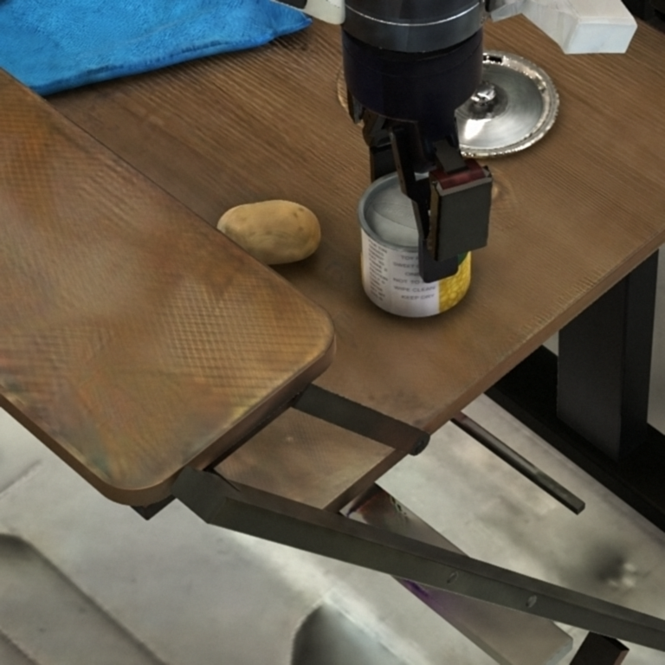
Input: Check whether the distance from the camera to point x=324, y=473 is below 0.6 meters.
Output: no
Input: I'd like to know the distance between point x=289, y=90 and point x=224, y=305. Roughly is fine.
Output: 0.3 meters
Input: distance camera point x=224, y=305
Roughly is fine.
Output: 1.1 meters
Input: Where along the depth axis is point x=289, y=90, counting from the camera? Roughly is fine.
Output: 1.4 meters
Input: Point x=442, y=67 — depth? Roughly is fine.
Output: 1.1 meters
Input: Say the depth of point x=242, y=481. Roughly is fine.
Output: 1.2 meters
